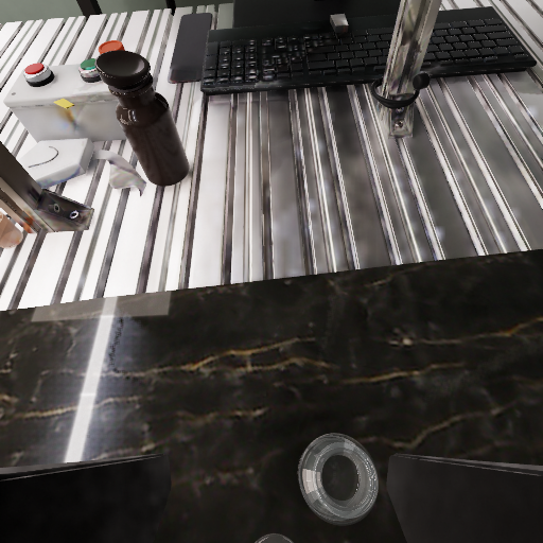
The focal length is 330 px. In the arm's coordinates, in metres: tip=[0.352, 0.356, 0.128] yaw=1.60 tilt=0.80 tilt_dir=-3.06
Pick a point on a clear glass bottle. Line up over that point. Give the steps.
Clear glass bottle: at (342, 465)
Spot straight below the gripper: (288, 466)
Offset right in the picture ≈ 0.033 m
Offset up in the picture ≈ 0.001 m
Picture right, in the arm's axes = (cos(yaw), sin(yaw)) = (cos(1.60), sin(1.60)) = (-0.029, 1.000)
Picture up, in the arm's axes = (-sin(yaw), cos(yaw)) = (-1.000, -0.029)
Move = offset right × picture right + offset up × picture up = 0.033 × (-0.029, 1.000) + 0.001 × (-1.000, -0.029) = (-0.002, 0.033) m
Goal = tip + move = (0.352, 0.356) + (-0.002, 0.033) = (0.350, 0.389) m
Distance to move = √((-0.002)² + 0.033²) = 0.033 m
Lined up before the move (within 0.02 m)? 0.033 ≥ 0.02, so no
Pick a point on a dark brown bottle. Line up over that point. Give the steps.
Dark brown bottle: at (152, 149)
Spot straight below the gripper: (288, 466)
Offset right in the picture ≈ -0.127 m
Offset up in the picture ≈ 0.275 m
Picture right, in the arm's axes = (cos(yaw), sin(yaw)) = (cos(1.60), sin(1.60)) = (-0.029, 1.000)
Picture up, in the arm's axes = (-sin(yaw), cos(yaw)) = (-1.000, -0.029)
Move = offset right × picture right + offset up × picture up = -0.127 × (-0.029, 1.000) + 0.275 × (-1.000, -0.029) = (-0.271, -0.135) m
Goal = tip + move = (0.352, 0.356) + (-0.271, -0.135) = (0.081, 0.221) m
Distance to move = √((-0.271)² + (-0.135)²) = 0.303 m
Lined up before the move (within 0.02 m)? 0.303 ≥ 0.02, so no
